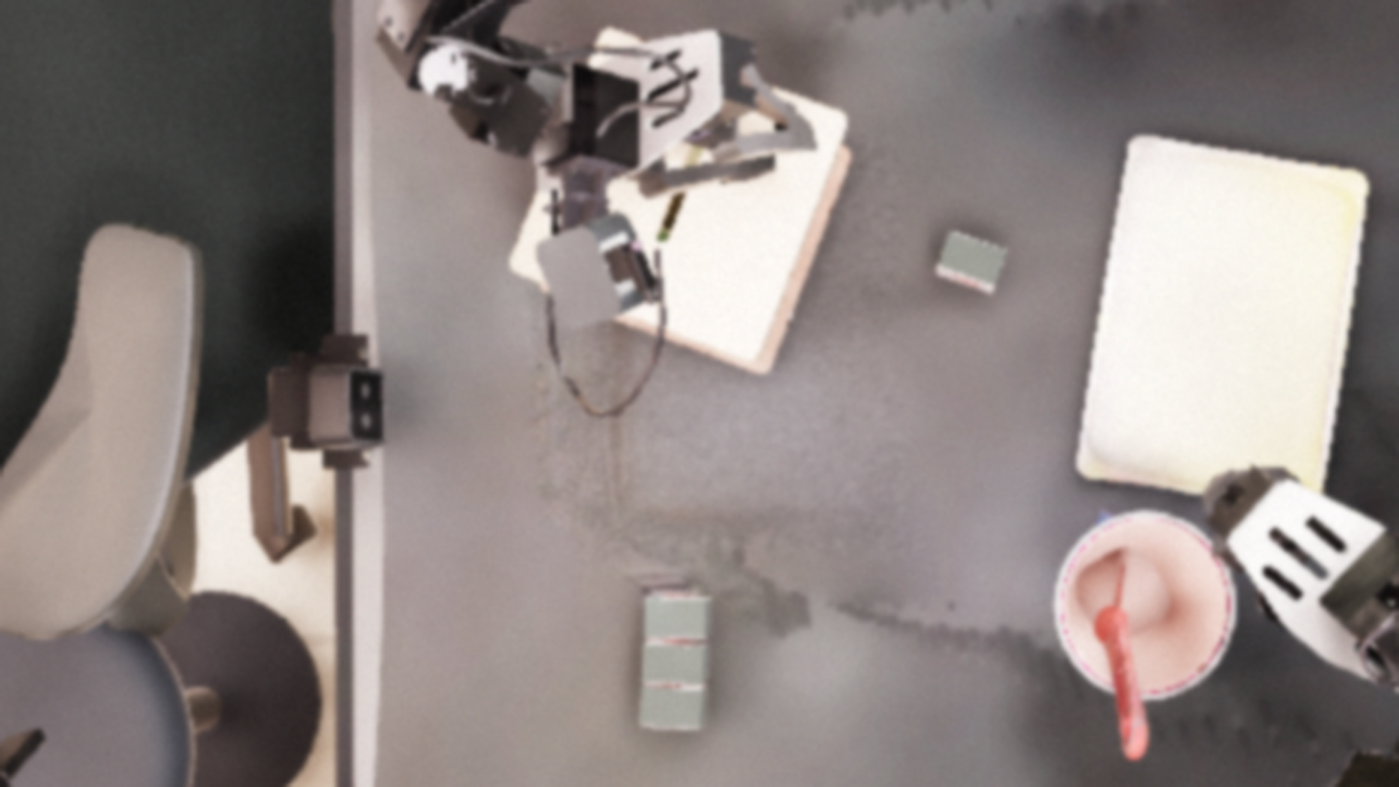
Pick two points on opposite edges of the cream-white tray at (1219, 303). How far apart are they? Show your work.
Actual size ≈ 14.2 cm
Edge pixels: (1100, 304), (1344, 341)
Size in pixels = sqrt((1344 - 1100)^2 + (341 - 304)^2) = 247 px
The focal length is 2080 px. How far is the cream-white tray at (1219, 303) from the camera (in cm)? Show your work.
Distance from the camera = focal length * actual size / size in pixels = 2080 * 14.2 / 247 = 119.6 cm
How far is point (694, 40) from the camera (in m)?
1.013
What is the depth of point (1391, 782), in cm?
83.0
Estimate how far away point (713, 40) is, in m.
1.002
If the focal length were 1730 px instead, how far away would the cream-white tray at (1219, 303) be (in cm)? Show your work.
Distance from the camera = focal length * actual size / size in pixels = 1730 * 14.2 / 247 = 99.5 cm
